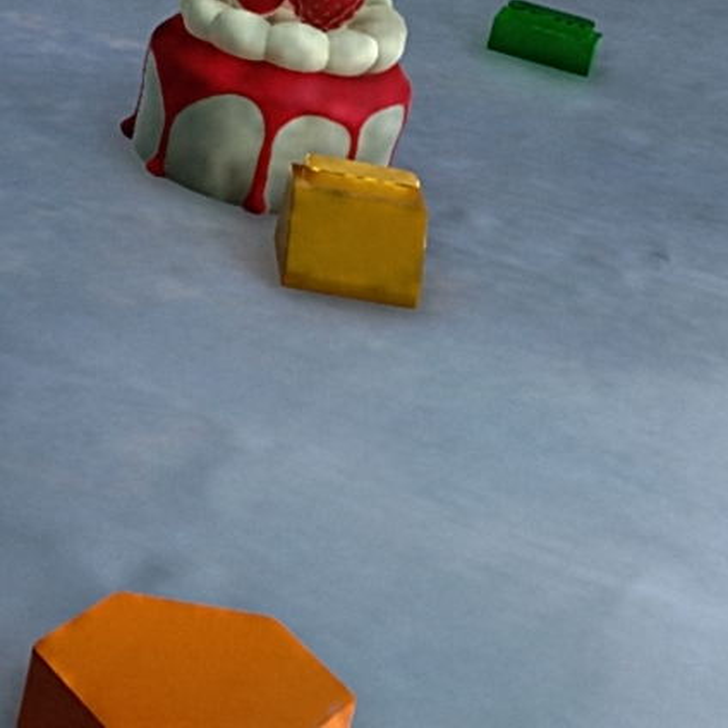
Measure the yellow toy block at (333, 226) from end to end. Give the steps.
Real size ≈ 3.6 cm
Edge pixels: (278, 217), (425, 242)
Size in pixels = sqrt((425 - 278)^2 + (242 - 217)^2) = 149 px
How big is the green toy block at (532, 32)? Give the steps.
Real size ≈ 3.3 cm
Edge pixels: (492, 21), (598, 51)
Size in pixels = sqrt((598 - 492)^2 + (51 - 21)^2) = 110 px
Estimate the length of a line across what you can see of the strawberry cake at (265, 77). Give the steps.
Real size ≈ 7.5 cm
Edge pixels: (125, 136), (403, 19)
Size in pixels = sqrt((403 - 125)^2 + (136 - 19)^2) = 302 px
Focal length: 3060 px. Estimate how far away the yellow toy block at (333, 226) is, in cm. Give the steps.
Depth = focal length * real size / size in pixels = 3060 * 3.6 / 149 = 73.9 cm
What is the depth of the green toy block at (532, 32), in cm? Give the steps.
Depth = focal length * real size / size in pixels = 3060 * 3.3 / 110 = 91.8 cm
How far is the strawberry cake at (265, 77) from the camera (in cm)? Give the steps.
Depth = focal length * real size / size in pixels = 3060 * 7.5 / 302 = 76.0 cm
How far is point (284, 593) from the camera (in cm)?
55.4
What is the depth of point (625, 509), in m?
0.625
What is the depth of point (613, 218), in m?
0.795
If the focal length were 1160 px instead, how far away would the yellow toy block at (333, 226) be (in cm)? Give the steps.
Depth = focal length * real size / size in pixels = 1160 * 3.6 / 149 = 28.0 cm
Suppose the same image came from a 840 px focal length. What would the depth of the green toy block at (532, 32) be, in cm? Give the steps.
Depth = focal length * real size / size in pixels = 840 * 3.3 / 110 = 25.2 cm
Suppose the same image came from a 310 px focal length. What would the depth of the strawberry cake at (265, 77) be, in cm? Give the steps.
Depth = focal length * real size / size in pixels = 310 * 7.5 / 302 = 7.7 cm
